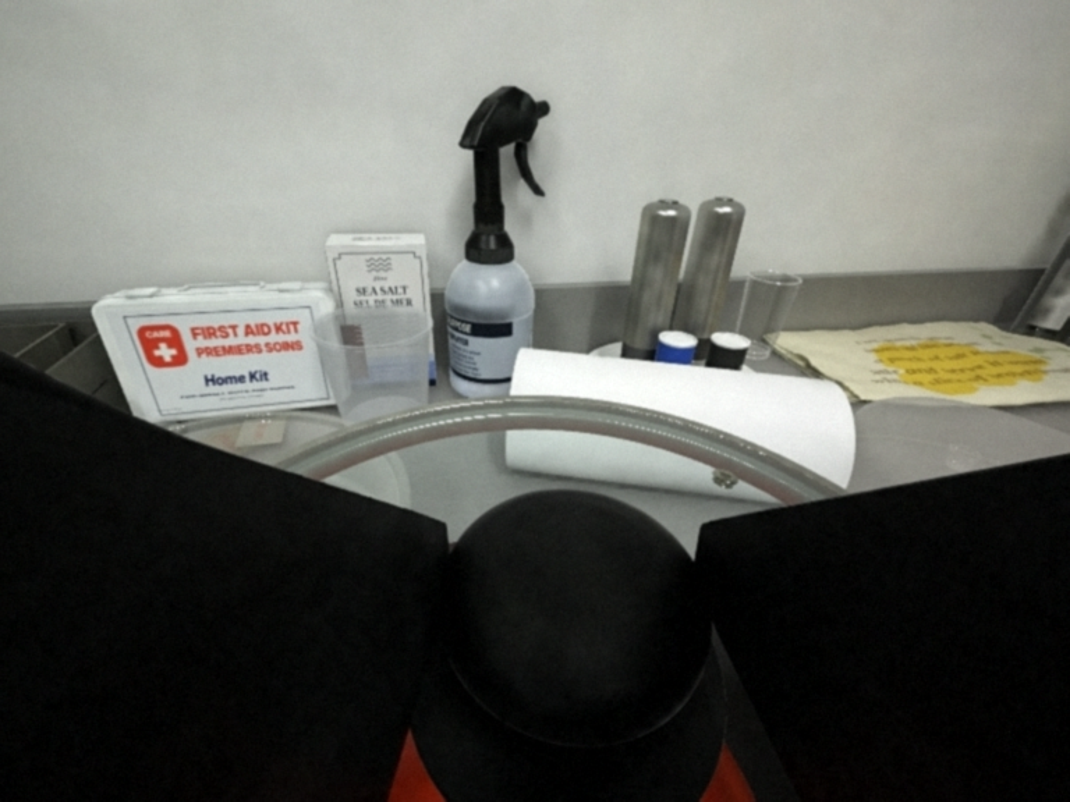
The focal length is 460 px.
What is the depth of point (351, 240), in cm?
47.5
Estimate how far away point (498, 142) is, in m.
0.440
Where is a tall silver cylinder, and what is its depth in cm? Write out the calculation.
Location: (652, 248)
Edge pixels: (631, 276), (677, 283)
Size in the image = √((677 - 631)² + (283 - 276)²) = 47 px
Actual size ≈ 4.9 cm
Depth = focal length · actual size / size in the image = 460 · 4.9 / 47 = 48.0 cm
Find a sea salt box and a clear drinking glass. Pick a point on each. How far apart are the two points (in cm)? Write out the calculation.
Sea salt box: at (362, 280), depth ≈ 48.0 cm
Clear drinking glass: at (757, 315), depth ≈ 63.5 cm
Difference across the image ≈ 48.7 cm
Depth difference = 63.5 - 48.0 = 15.5 cm
Distance = √(difference across the image² + depth difference²) = √(48.7² + 15.5²) = 51.1 cm
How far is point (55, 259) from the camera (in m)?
0.464
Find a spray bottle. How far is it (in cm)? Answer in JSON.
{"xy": [486, 277], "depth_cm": 47.6}
